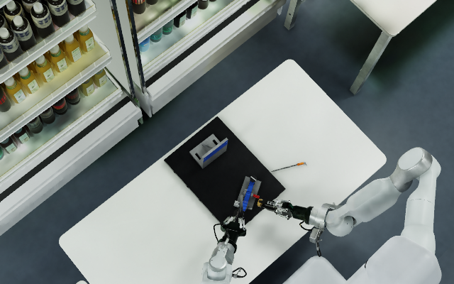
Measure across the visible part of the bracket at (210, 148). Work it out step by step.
Real span: about 8.8 cm
Opposite edges: (204, 140), (217, 157)
Apparent span = sqrt((217 - 204)^2 + (157 - 140)^2) = 21 px
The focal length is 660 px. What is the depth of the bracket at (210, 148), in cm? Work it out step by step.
Depth = focal length * real span / apparent span = 660 * 8.8 / 21 = 276.6 cm
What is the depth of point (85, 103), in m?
3.096
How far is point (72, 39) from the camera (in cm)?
260.0
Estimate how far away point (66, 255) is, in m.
3.171
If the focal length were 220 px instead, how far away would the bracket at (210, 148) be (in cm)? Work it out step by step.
Depth = focal length * real span / apparent span = 220 * 8.8 / 21 = 92.2 cm
